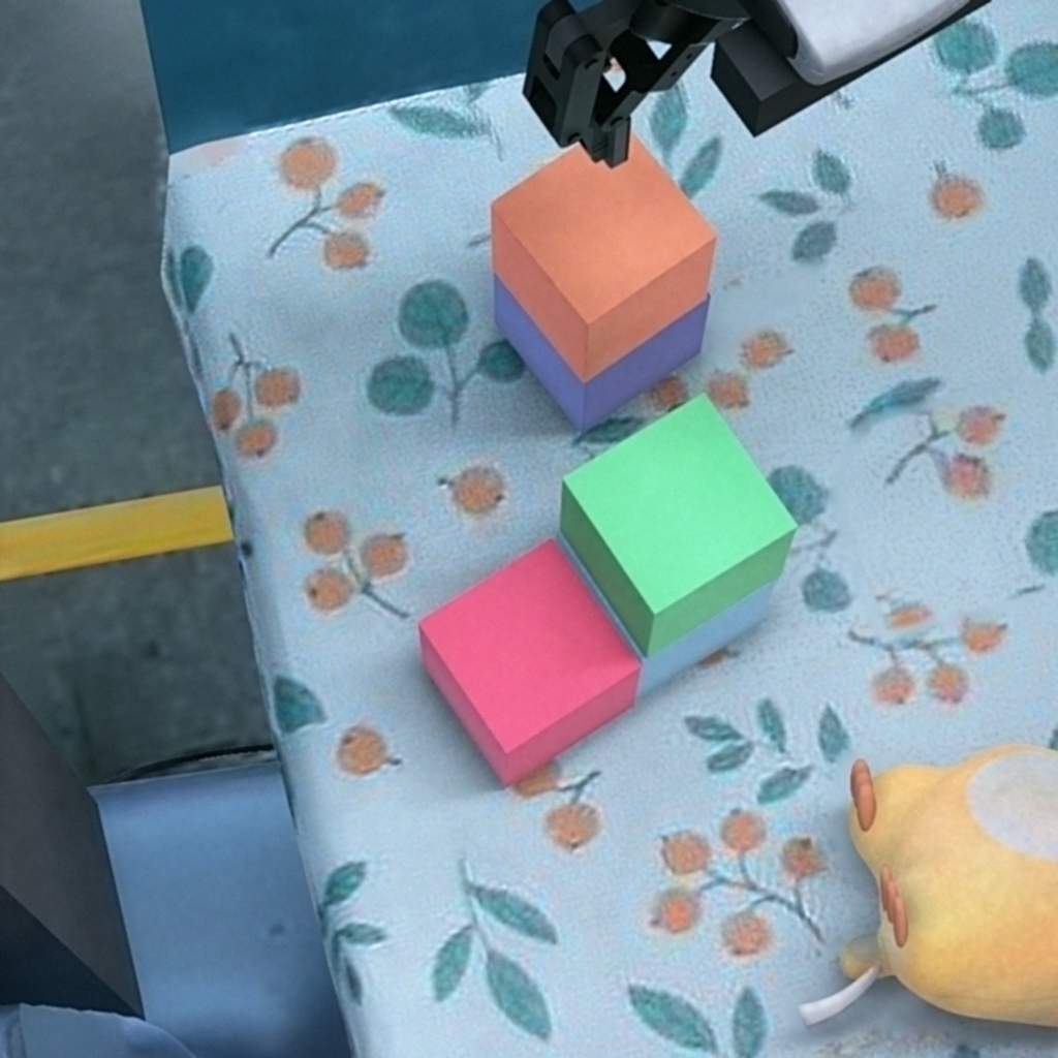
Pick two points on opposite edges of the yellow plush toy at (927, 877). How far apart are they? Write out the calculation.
Real span ≈ 10.3 cm
Edge pixels: (927, 766), (927, 1001)
Span in the image = 1001 − 766 = 235 px
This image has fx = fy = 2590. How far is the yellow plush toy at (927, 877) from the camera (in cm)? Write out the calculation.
Depth = focal length × real span ÷ span in the image = 2590 × 10.3 ÷ 235 = 113.5 cm
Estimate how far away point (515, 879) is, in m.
1.163
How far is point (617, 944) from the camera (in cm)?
115.4
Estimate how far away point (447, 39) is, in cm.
129.3
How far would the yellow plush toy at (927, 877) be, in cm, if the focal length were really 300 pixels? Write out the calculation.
Depth = focal length × real span ÷ span in the image = 300 × 10.3 ÷ 235 = 13.1 cm
